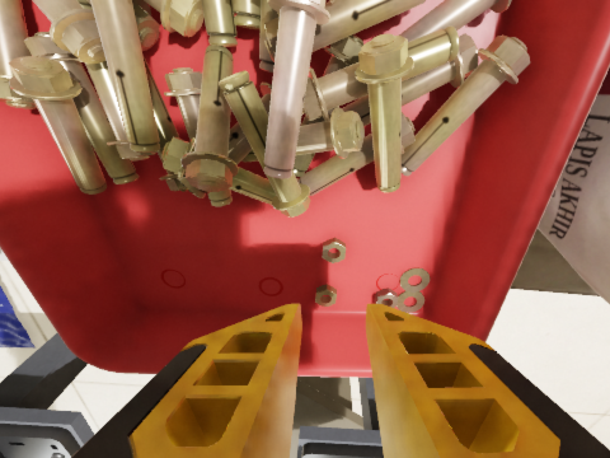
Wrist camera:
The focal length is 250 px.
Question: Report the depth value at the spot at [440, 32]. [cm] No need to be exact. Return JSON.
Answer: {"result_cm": 8}

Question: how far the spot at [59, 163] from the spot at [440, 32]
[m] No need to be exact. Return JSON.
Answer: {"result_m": 0.18}

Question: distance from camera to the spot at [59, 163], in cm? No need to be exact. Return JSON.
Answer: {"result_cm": 14}

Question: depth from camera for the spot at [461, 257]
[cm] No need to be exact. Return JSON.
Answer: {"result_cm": 13}

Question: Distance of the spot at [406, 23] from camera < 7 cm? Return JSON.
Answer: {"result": false}

